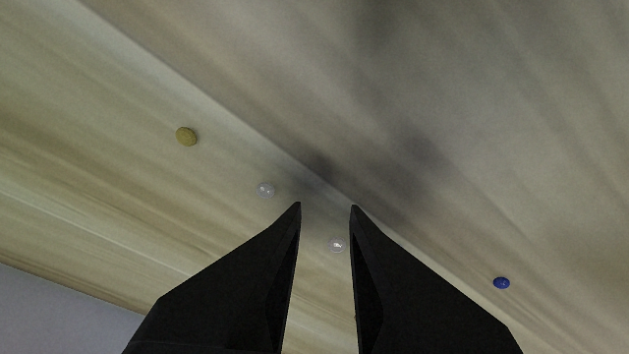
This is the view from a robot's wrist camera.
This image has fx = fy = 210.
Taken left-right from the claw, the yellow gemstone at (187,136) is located eight centimetres left.
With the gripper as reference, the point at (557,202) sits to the right.
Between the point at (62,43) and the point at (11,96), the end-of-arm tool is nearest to the point at (62,43).
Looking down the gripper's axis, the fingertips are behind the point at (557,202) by two centimetres.
